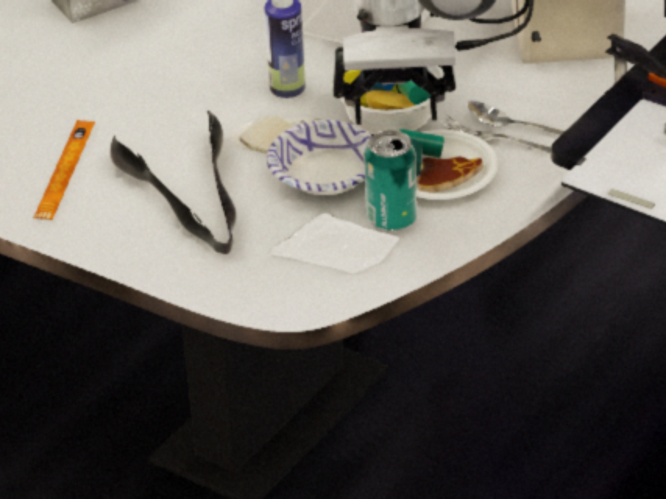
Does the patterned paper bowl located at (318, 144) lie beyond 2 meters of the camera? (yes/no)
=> yes
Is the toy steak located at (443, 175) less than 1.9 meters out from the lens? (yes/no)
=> no
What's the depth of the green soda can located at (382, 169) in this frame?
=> 3.30 meters
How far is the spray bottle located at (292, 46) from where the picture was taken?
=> 3.55 meters
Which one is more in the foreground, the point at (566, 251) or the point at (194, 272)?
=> the point at (194, 272)
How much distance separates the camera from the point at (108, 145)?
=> 3.53 meters
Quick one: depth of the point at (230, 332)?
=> 3.25 meters
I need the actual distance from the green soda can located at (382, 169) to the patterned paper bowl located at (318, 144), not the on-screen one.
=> 0.22 meters
